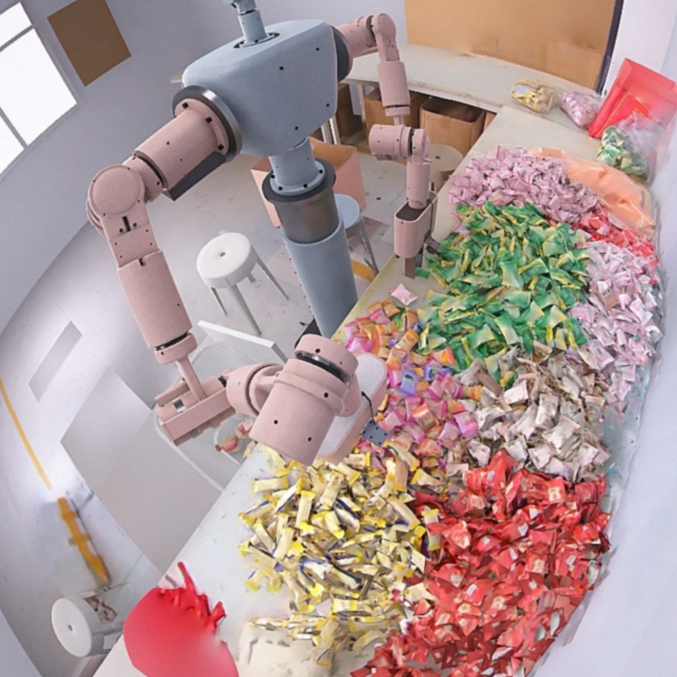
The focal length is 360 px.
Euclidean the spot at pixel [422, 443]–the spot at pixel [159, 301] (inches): 21.0
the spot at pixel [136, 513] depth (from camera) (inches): 55.7
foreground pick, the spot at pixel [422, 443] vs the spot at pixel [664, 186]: spot at pixel [422, 443]
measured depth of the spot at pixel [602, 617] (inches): 13.3
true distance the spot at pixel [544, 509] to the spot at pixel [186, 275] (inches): 84.8
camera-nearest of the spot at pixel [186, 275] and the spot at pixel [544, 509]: spot at pixel [544, 509]
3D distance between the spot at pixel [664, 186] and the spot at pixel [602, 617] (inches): 52.0
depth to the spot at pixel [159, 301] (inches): 17.0
